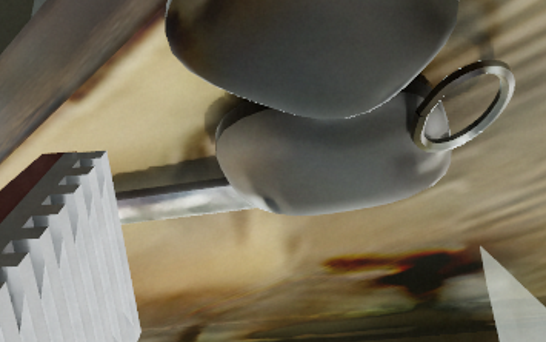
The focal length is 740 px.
spatial distance the black keys at column 303, row 51 to the surface at column 103, row 225: 29 millimetres
more distant of the surface at column 323, row 199 / the black keys at column 303, row 51: The surface at column 323, row 199
the surface at column 428, row 19 depth (from camera): 77 millimetres
the surface at column 0, row 25 farther than the surface at column 326, row 131 by: 412 millimetres
more remote of the surface at column 126, row 281 and the surface at column 286, row 139: The surface at column 286, row 139
camera-to-surface at column 103, row 225 distance: 67 millimetres
spatial distance the surface at column 286, row 139 to the surface at column 428, row 19: 28 millimetres
